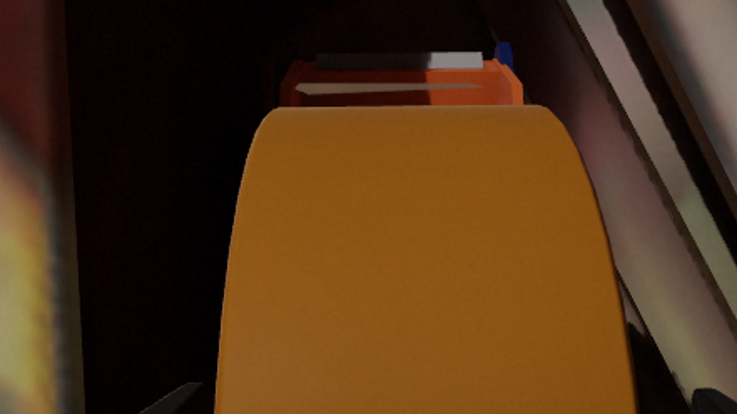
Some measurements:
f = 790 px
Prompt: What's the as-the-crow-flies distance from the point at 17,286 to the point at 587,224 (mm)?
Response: 84 mm

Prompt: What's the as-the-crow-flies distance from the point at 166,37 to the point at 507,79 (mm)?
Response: 87 mm

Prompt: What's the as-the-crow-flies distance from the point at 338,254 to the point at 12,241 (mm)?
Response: 49 mm

